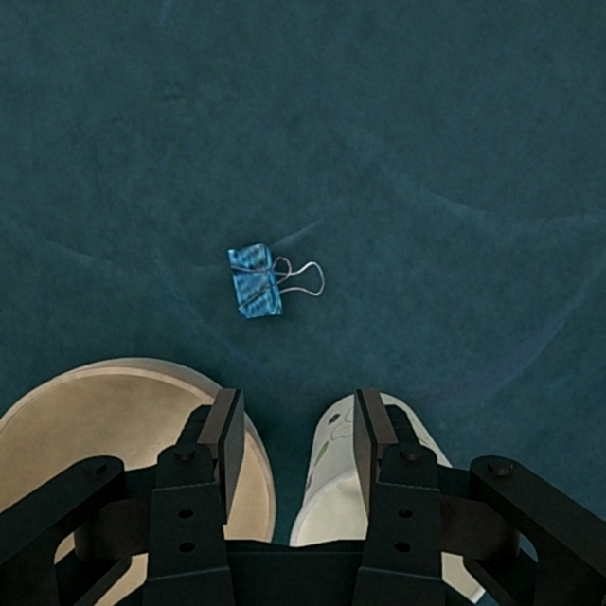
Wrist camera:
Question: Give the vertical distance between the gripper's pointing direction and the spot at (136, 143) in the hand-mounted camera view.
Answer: 8.3 cm up.

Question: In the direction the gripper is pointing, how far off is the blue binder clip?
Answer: 9.0 cm.

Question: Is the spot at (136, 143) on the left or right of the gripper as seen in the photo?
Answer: Left.

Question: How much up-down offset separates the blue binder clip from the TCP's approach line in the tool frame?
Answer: 2.6 cm up.

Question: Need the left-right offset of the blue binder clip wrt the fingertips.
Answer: 1.8 cm to the left.

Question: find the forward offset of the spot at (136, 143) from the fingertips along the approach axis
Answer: 9.9 cm.

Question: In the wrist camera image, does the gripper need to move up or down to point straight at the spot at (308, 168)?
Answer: Up.

